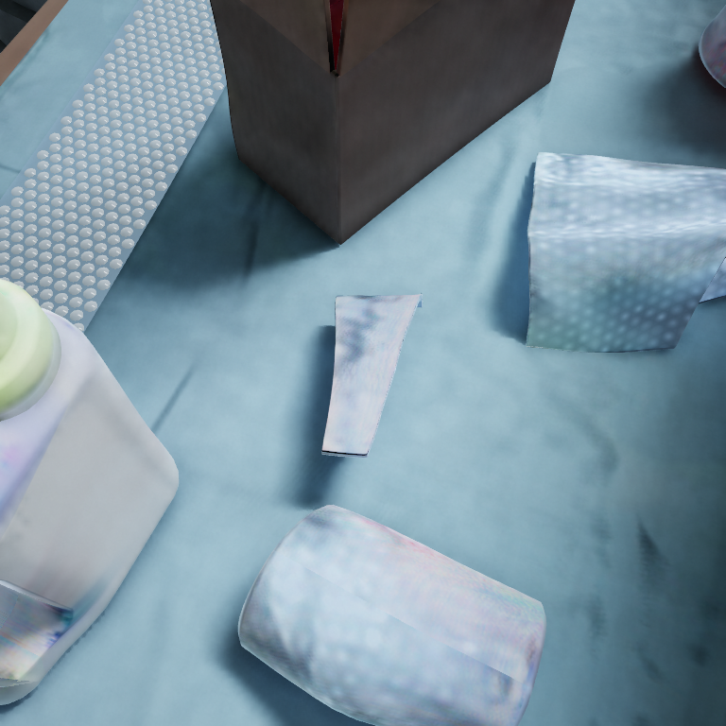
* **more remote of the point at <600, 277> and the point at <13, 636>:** The point at <600, 277>.
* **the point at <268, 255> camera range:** 0.460 m.
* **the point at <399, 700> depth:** 0.280 m.
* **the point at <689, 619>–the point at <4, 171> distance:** 0.507 m.
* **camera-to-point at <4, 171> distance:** 0.496 m.
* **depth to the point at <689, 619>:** 0.355 m.
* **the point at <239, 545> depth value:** 0.374 m.
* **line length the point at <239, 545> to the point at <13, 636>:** 0.110 m.
